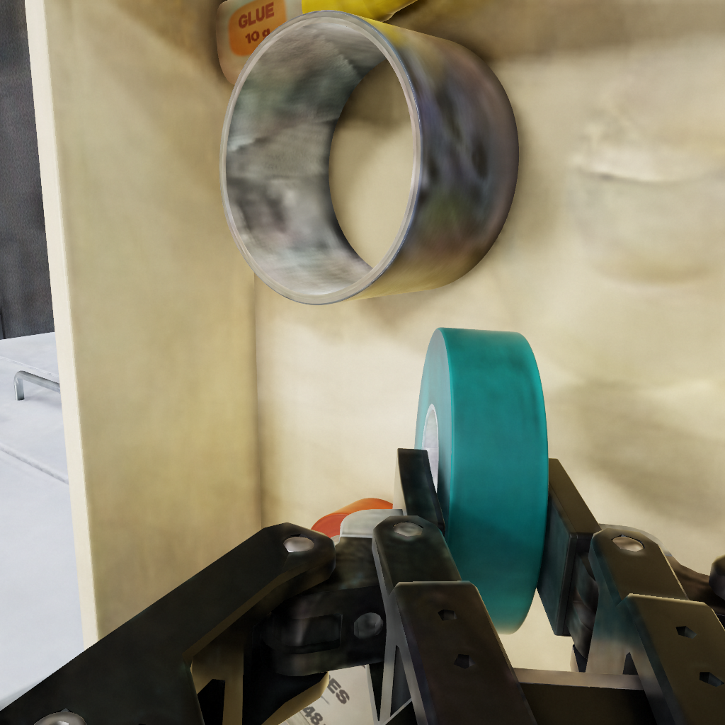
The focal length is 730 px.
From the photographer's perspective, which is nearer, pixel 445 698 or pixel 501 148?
pixel 445 698

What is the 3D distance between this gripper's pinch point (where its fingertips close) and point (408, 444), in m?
0.093

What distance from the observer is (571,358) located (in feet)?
0.708

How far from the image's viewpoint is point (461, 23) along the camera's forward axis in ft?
0.725

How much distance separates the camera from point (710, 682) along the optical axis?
0.288ft

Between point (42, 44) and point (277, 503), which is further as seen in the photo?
point (277, 503)

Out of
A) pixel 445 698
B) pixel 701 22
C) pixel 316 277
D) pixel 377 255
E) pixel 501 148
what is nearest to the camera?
pixel 445 698

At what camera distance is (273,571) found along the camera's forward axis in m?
0.110

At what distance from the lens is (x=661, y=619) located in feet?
0.319

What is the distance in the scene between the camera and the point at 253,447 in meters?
0.317

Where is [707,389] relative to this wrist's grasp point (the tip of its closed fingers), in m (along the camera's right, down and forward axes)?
(0.064, -0.024, 0.021)

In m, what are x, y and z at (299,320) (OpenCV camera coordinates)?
(-0.025, -0.017, 0.289)

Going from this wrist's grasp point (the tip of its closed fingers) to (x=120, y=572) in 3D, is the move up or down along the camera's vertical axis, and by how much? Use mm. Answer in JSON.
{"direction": "down", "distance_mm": 48}

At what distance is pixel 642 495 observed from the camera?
20.8 centimetres

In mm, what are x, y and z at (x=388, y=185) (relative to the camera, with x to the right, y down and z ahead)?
(9, -60, 249)

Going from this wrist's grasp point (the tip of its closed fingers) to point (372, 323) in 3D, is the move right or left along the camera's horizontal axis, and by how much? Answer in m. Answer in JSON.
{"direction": "left", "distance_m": 0.023}

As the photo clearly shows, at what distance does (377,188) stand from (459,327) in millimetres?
57

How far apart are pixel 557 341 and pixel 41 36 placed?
184mm

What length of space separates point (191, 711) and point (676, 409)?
158 millimetres

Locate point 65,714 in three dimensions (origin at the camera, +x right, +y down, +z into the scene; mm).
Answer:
(-32, 38, 80)

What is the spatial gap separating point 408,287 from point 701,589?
0.124 m

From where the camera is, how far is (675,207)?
189mm

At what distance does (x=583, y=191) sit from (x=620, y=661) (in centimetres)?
13.8

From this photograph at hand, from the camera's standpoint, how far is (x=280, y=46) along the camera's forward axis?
0.695 feet

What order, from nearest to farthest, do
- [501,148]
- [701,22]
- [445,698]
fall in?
[445,698] < [701,22] < [501,148]

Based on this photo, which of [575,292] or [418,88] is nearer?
[418,88]
